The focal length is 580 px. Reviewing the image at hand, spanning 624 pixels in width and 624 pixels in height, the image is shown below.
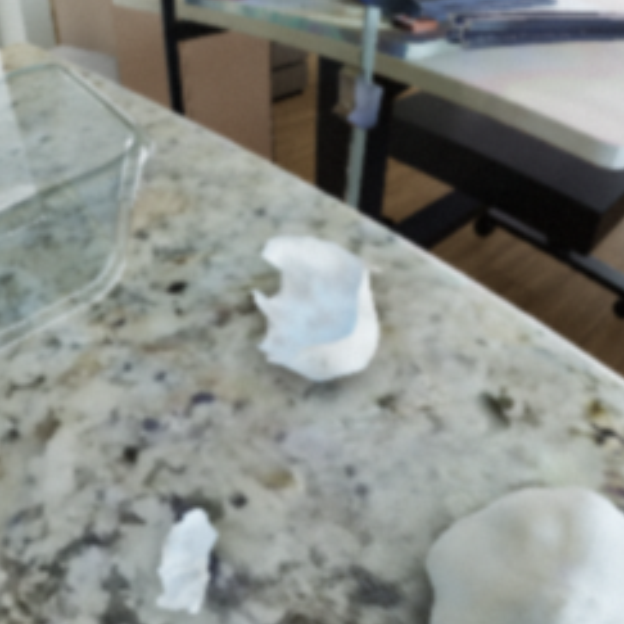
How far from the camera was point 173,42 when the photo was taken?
0.601 metres

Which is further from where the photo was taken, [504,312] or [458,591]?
[504,312]

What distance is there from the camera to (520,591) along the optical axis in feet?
0.333

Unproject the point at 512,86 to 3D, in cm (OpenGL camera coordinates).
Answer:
(14.5, 17.1, -38.9)

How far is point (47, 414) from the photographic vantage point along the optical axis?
0.182 meters

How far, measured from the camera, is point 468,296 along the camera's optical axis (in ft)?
0.734

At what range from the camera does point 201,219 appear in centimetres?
26.3

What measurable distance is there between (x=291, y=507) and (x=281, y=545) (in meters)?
0.013

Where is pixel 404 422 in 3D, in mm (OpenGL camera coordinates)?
(29, -35, -180)

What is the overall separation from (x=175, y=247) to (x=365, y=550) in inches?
6.12

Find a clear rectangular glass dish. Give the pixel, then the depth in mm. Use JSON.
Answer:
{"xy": [57, 247], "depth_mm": 182}

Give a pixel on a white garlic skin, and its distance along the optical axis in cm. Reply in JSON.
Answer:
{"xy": [319, 317], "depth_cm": 20.9}

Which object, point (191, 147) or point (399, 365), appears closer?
point (399, 365)

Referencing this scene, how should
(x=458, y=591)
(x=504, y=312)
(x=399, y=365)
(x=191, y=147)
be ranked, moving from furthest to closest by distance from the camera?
(x=191, y=147), (x=504, y=312), (x=399, y=365), (x=458, y=591)

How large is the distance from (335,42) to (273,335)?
0.353 m

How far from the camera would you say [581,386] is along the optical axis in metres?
0.190

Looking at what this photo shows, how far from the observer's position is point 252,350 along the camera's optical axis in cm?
20.3

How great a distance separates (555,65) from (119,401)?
0.449 m

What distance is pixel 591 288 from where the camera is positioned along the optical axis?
1.635 metres
